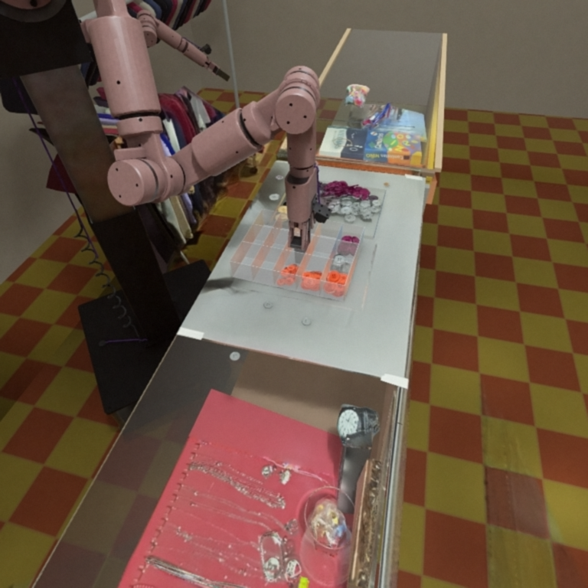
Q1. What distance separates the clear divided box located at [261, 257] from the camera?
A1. 84.7 centimetres.

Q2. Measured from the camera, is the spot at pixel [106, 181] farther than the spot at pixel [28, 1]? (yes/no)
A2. Yes.

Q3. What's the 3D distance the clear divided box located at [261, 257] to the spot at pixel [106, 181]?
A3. 56.4 centimetres.

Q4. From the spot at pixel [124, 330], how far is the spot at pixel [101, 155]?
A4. 78.5 centimetres.

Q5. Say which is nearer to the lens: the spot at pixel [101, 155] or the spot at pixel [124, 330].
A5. The spot at pixel [101, 155].

